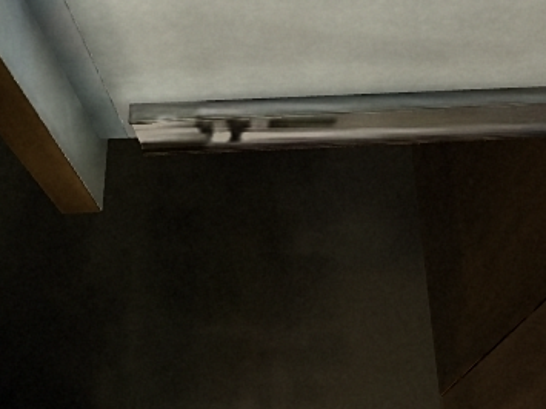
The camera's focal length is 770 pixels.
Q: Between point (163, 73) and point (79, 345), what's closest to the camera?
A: point (163, 73)
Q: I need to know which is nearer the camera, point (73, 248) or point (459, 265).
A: point (459, 265)
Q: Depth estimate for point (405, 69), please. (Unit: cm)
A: 30.8 centimetres
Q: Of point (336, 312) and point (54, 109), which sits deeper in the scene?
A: point (336, 312)
